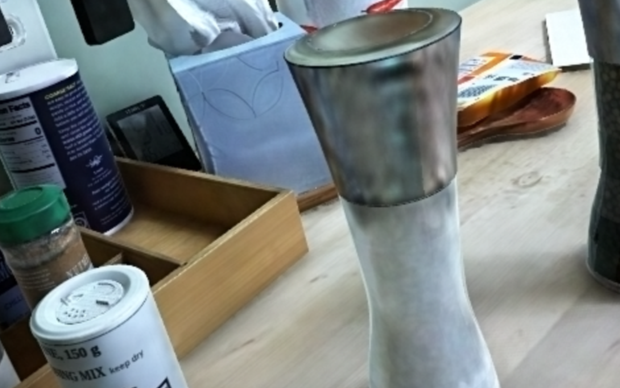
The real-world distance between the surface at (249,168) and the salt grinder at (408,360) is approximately 29 centimetres.
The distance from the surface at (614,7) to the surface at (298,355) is 24 centimetres.
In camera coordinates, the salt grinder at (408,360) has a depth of 29 centimetres.
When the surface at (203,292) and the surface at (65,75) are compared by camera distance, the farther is the surface at (65,75).
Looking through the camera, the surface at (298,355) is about 39 centimetres away.
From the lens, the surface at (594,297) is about 38 centimetres away.
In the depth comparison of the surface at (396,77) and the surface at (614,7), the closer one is the surface at (396,77).
